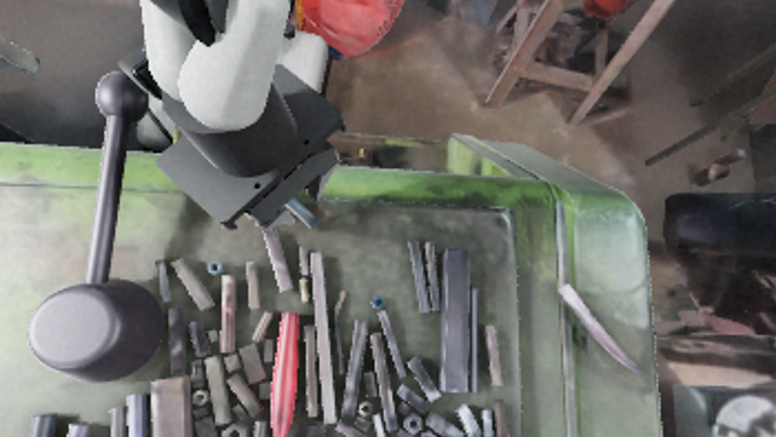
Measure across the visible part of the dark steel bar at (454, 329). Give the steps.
Physical size: about 12.3 cm
Endpoints: (453, 392), (456, 250)
Apparent size = sqrt((456 - 453)^2 + (392 - 250)^2) = 142 px
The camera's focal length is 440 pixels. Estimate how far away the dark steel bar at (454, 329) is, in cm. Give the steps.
Distance from the camera = focal length * physical size / apparent size = 440 * 12.3 / 142 = 38.1 cm
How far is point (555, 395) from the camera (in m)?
0.43
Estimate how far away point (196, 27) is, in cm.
18.1
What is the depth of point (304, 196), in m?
0.41
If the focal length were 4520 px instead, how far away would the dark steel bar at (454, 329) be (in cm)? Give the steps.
Distance from the camera = focal length * physical size / apparent size = 4520 * 12.3 / 142 = 391.5 cm
